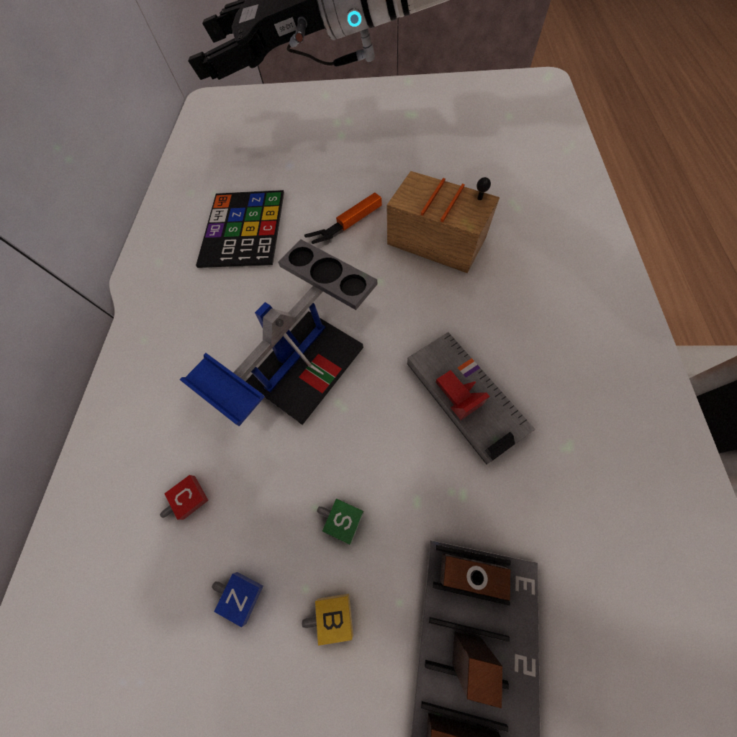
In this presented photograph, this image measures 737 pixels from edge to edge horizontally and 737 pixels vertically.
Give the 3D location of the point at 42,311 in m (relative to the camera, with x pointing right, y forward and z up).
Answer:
(-0.313, 0.320, 0.055)

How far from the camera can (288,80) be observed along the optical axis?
2.976 ft

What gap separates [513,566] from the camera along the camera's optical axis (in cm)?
24.5

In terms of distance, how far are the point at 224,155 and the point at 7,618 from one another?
54.7cm

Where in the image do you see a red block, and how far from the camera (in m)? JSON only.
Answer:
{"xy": [184, 494], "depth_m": 0.278}

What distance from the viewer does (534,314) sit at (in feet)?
1.110

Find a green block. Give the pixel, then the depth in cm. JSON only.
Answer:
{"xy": [340, 526], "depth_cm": 26.0}

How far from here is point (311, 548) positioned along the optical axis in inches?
10.40

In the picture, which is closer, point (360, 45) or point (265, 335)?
point (265, 335)

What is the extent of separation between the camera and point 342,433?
300 millimetres

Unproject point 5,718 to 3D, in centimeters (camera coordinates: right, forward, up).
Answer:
(-25.3, 23.3, -24.4)

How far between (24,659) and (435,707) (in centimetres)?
29.8

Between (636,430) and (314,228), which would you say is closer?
(636,430)

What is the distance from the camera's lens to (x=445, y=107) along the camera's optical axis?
0.489 meters

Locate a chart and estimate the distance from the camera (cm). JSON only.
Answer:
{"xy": [242, 236], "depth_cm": 40.1}

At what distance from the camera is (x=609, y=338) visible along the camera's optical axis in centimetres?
32.2

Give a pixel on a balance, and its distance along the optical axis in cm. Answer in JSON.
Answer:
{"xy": [296, 388], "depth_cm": 31.2}

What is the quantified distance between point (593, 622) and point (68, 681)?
376mm

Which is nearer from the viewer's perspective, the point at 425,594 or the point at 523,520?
the point at 425,594

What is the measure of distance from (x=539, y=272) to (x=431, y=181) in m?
0.150

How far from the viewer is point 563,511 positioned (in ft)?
0.866
